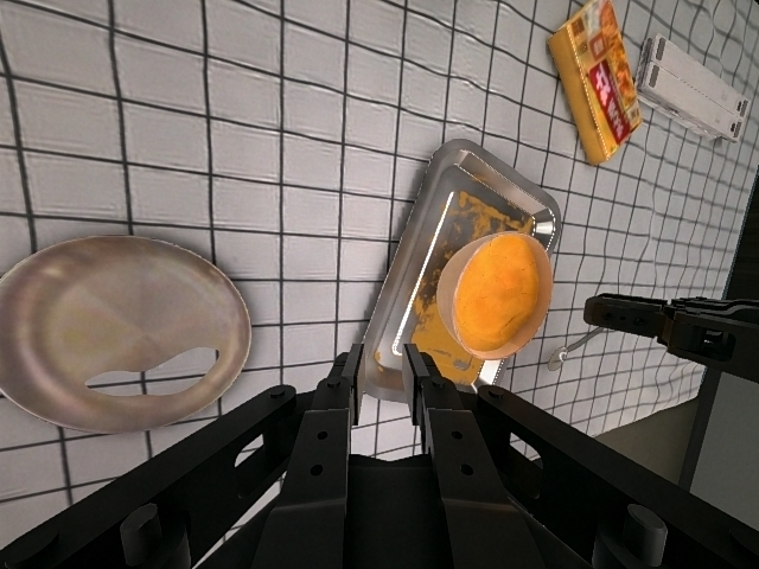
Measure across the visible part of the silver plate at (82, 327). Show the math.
True span ≈ 14.1 cm
Opposite edges: (125, 234), (125, 433)
Span in the image = 433 - 234 = 199 px
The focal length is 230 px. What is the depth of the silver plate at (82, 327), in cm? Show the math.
Depth = focal length * true span / span in the image = 230 * 14.1 / 199 = 16.3 cm
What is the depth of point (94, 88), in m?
0.143
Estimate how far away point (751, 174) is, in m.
0.446
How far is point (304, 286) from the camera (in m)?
0.203
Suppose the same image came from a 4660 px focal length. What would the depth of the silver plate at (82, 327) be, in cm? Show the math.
Depth = focal length * true span / span in the image = 4660 * 14.1 / 199 = 330.2 cm
